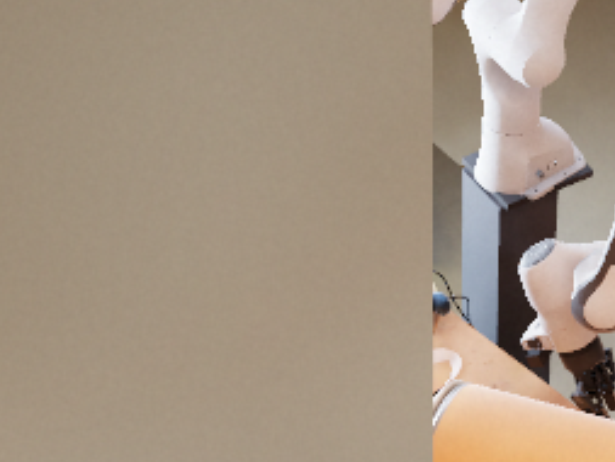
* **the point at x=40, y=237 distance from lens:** 1.48 metres.
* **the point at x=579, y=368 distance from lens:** 3.14 metres.
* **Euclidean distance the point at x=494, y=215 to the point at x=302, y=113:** 2.24 metres.
